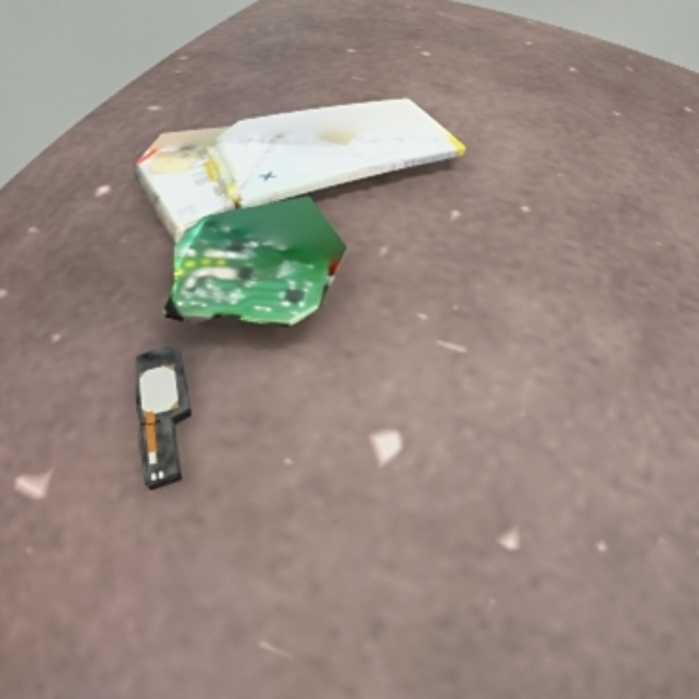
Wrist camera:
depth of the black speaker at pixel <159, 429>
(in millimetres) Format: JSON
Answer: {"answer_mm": 168}
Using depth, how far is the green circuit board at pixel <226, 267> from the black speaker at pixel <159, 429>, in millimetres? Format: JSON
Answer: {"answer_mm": 56}
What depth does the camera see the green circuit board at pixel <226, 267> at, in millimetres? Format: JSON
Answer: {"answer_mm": 191}
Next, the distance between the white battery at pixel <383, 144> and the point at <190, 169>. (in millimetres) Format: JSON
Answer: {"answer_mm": 80}
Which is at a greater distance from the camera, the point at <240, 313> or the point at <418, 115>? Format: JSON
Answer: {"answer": "point at <418, 115>"}
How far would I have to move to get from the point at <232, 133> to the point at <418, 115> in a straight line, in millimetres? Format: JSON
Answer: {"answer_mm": 81}
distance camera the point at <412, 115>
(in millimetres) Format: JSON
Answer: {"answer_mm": 257}
